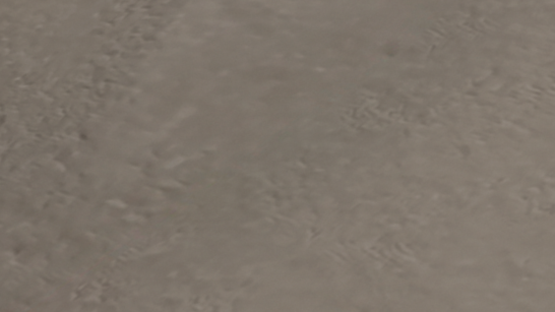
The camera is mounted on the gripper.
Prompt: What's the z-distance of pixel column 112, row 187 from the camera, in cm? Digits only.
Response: 27.7

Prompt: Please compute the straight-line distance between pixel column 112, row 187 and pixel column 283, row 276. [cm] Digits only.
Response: 6.4

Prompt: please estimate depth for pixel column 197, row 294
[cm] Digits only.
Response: 24.7

